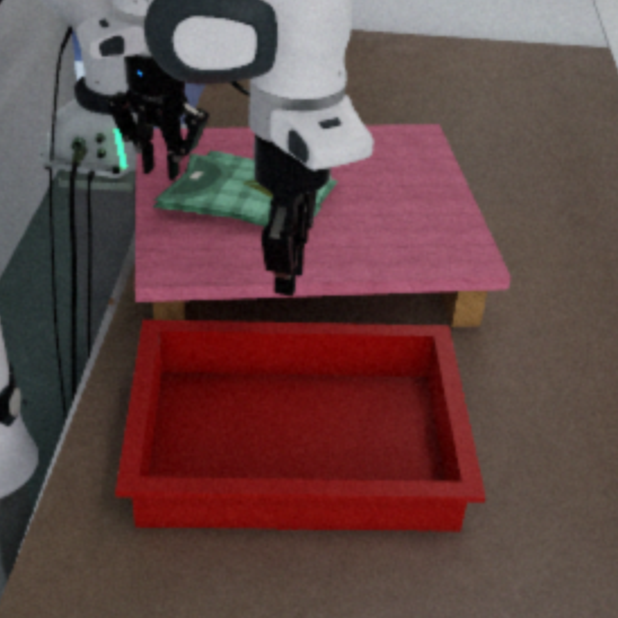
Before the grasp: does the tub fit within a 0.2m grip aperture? no
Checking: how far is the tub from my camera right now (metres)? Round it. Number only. 1.2
